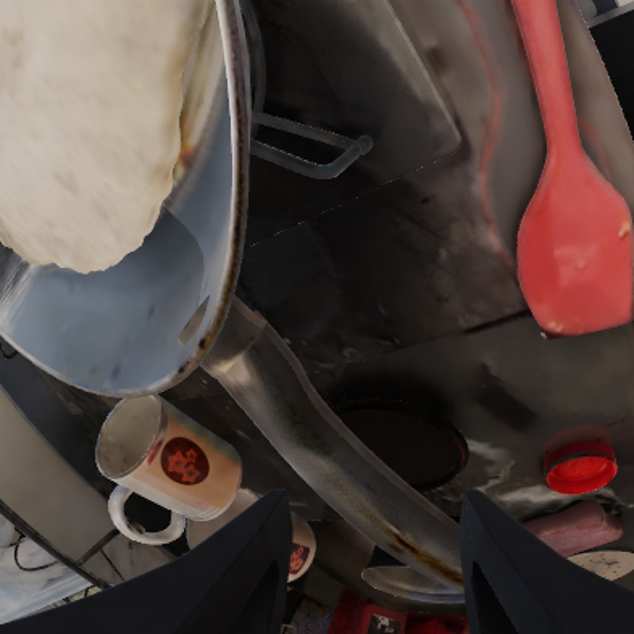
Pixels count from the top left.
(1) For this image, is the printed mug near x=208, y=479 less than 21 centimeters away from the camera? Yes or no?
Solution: no
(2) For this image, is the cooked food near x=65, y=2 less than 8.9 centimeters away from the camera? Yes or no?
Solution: no
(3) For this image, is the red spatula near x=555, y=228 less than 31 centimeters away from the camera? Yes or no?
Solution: yes
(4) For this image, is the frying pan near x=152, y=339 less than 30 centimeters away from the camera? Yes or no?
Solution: yes
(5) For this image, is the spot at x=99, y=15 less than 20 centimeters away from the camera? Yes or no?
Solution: yes
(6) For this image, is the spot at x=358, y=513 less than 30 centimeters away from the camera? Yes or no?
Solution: yes
